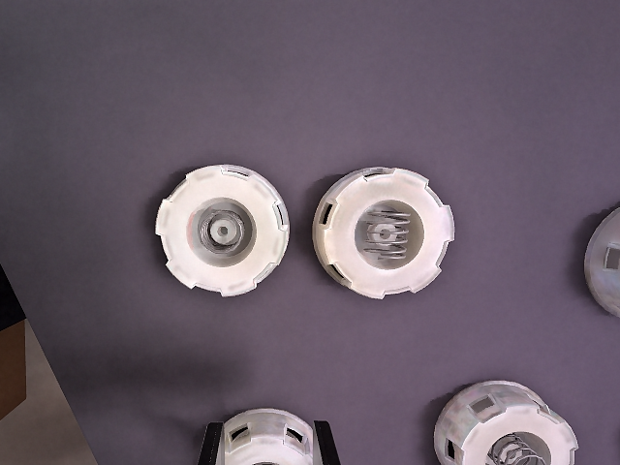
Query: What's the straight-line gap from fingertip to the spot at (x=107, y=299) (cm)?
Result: 10.7 cm.
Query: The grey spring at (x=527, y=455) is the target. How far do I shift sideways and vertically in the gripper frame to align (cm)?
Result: Right by 12.4 cm; down by 2.5 cm.
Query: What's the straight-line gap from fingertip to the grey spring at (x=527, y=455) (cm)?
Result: 12.8 cm.
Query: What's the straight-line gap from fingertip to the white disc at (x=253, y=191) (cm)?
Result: 10.5 cm.
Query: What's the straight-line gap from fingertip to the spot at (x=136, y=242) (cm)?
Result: 11.2 cm.
